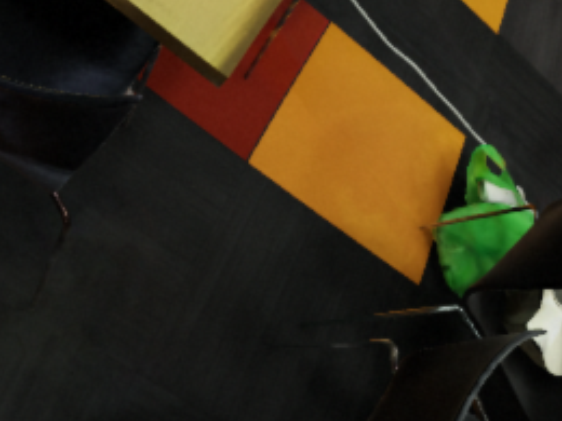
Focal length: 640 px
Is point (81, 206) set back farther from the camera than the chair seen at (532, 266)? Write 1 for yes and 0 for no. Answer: 1
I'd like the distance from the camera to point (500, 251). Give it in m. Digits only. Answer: 1.73
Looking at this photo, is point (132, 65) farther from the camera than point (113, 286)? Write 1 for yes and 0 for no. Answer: 0
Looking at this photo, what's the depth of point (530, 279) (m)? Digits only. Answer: 1.06
